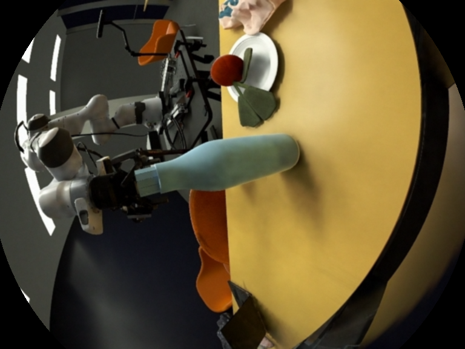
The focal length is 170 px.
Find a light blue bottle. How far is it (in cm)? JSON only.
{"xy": [198, 174], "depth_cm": 18.8}
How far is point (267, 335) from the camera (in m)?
0.55
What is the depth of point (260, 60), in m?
0.29
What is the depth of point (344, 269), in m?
0.23
